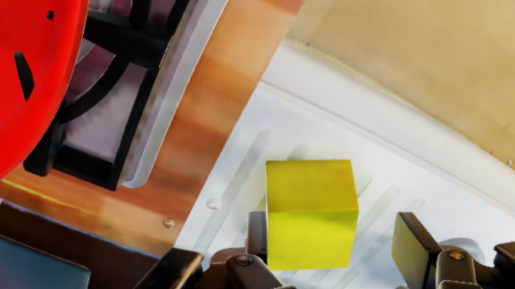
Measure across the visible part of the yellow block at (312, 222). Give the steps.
Actual size ≈ 5.4 cm
Edges: (311, 159), (314, 269)
Apparent size = sqrt((314 - 311)^2 + (269 - 159)^2) = 110 px
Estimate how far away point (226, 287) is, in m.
0.115
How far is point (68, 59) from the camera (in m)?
0.099
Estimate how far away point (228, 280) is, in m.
0.116
